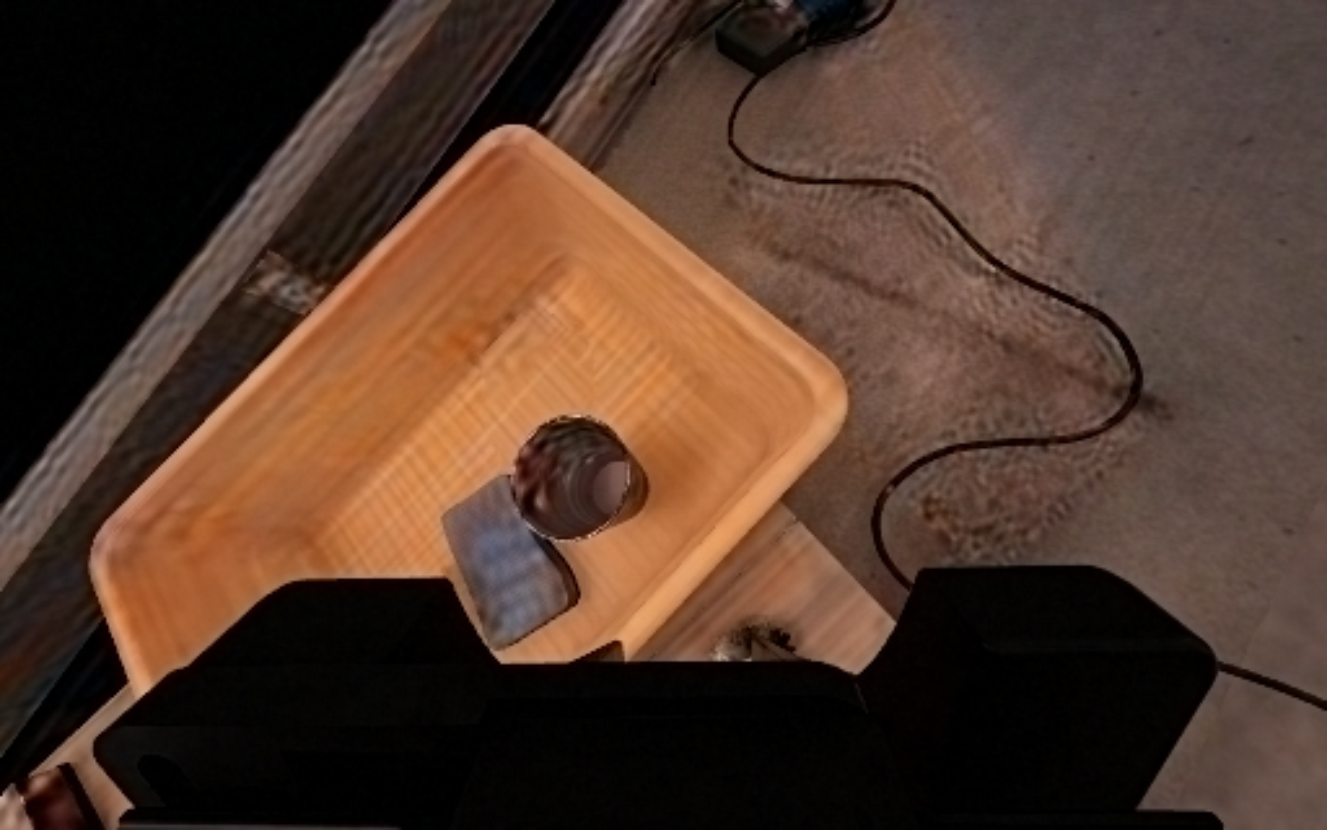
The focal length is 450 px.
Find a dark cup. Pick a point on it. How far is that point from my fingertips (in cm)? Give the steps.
Where the fingertips would meet: at (687, 650), depth: about 14.7 cm
Dark cup: at (600, 475), depth: about 36.2 cm
Forward = object depth - fingertip depth = 36.2 - 14.7 = 21.5 cm
Right of the fingertips: about -5.8 cm
Down from the fingertips: about -2.8 cm
Straight-line distance = sqrt(forward^2 + right^2 + down^2) = sqrt(21.5^2 + (-5.8)^2 + (-2.8)^2) = 22.4 cm
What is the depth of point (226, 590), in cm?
33.2
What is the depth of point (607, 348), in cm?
39.0
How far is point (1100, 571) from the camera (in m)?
0.045
